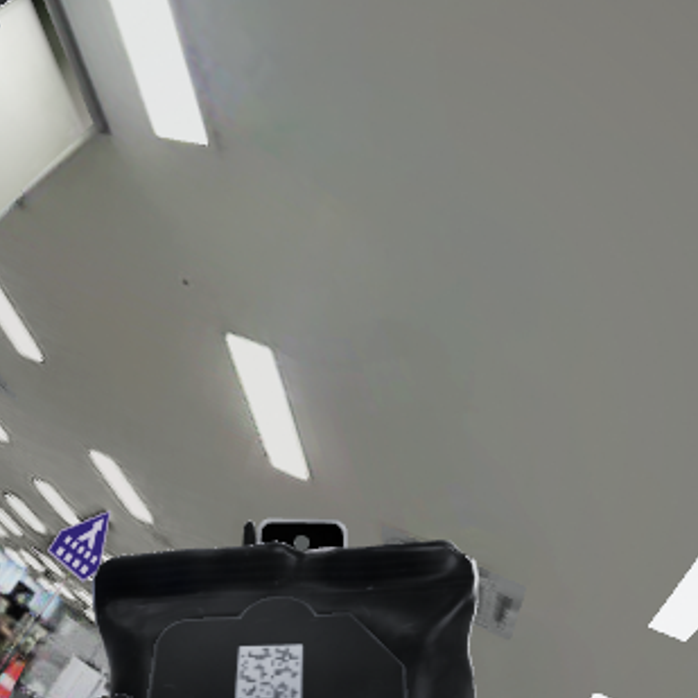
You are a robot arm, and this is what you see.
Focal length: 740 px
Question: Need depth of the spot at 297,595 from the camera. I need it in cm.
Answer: 15.6

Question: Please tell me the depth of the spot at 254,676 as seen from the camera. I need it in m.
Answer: 0.140

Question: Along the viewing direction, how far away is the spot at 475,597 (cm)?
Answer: 15.3

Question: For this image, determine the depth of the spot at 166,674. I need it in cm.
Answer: 14.2

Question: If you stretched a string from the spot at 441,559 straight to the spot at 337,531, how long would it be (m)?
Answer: 0.182

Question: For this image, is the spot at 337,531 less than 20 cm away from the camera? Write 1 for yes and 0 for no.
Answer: 0

